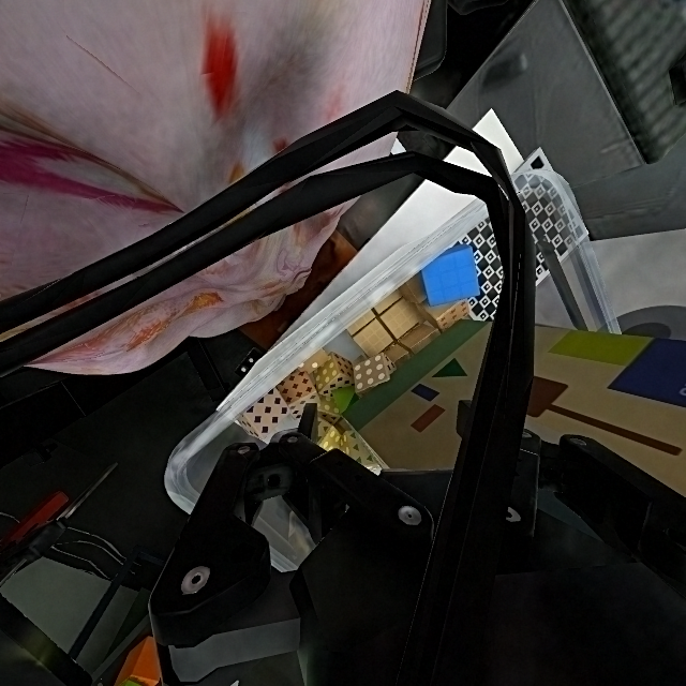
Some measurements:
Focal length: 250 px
- the blue puzzle cube near (449, 273) ↔ pixel (79, 210) distance: 0.302 m
- the blue puzzle cube near (449, 273) depth (from camera): 0.295 m
- camera depth of pixel (234, 267): 0.138 m
- 3D distance between pixel (666, 399) and pixel (249, 95): 0.277 m
- proximity winner pixel (20, 404) vs pixel (249, 95): pixel (249, 95)
- depth order pixel (79, 210) vs pixel (4, 336) - farther: pixel (4, 336)
